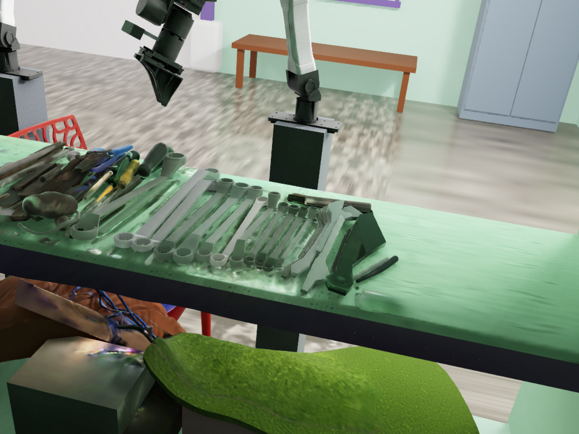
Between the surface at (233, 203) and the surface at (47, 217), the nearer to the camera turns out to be the surface at (47, 217).
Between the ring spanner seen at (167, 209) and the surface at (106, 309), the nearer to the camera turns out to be the ring spanner seen at (167, 209).
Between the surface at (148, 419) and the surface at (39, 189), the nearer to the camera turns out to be the surface at (39, 189).
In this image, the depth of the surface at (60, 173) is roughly 1.012 m.
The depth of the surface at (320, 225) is 1.002 m.
